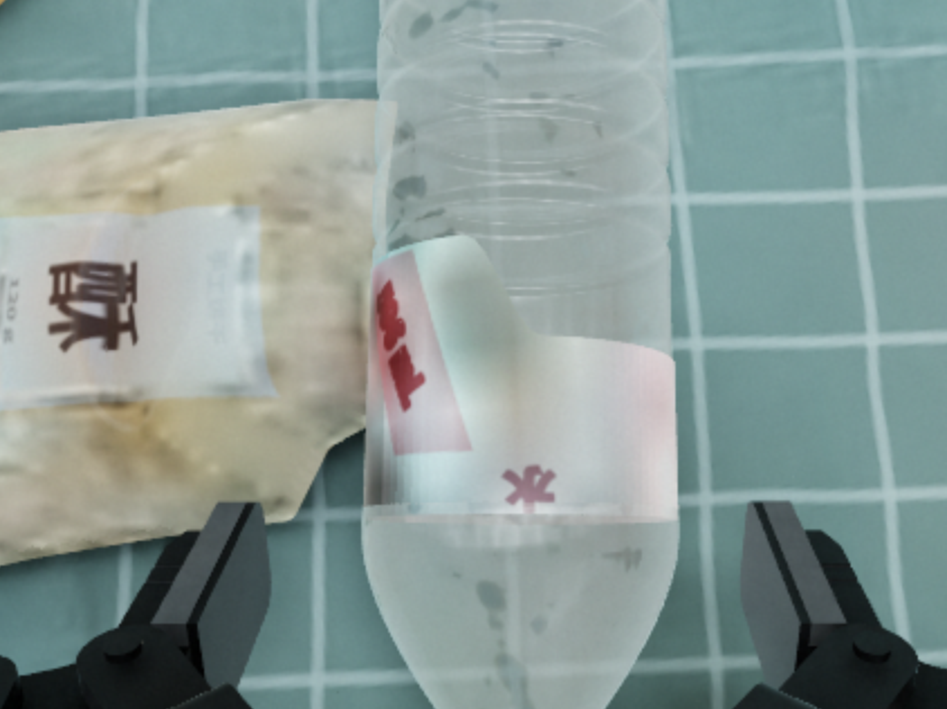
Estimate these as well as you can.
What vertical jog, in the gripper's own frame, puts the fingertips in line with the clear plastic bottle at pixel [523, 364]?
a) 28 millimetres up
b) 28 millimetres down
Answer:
a
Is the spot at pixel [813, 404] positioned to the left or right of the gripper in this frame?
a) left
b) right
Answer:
b
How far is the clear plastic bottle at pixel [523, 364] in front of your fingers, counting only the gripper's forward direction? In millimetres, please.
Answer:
10 millimetres
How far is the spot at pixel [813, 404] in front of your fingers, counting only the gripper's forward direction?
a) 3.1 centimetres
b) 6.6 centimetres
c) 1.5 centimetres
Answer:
b
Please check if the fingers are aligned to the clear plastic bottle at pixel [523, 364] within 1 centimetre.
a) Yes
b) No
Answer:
b
